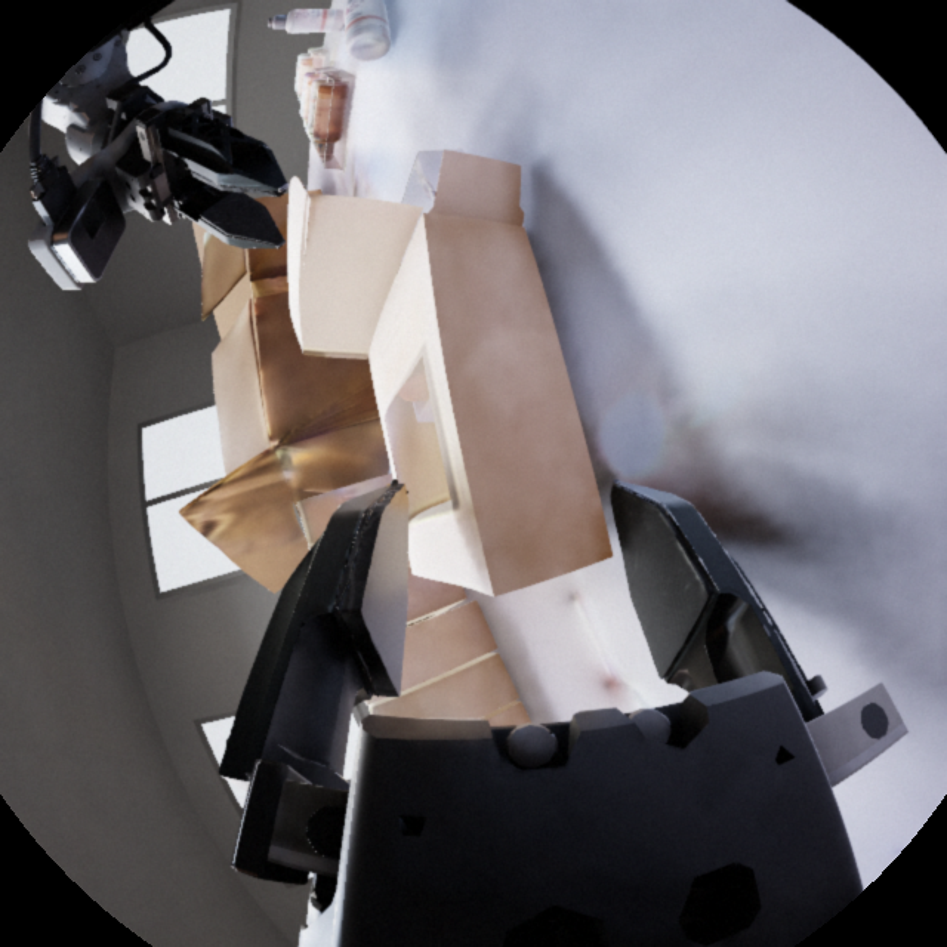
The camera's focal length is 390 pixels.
How far does the bottle trays at pixel (345, 93) sit to either side of the jaws (meters)? Round it. Digits only. Count right as positive.
-0.11

Is the gap between the fingertips and the white bottle at pixel (361, 45) smaller than 0.2 m? (Y/N)
N.

What is the projected distance from the fingertips to the bottle trays at pixel (345, 93) along the approach direction (meters)? Round it. Digits only.
0.25

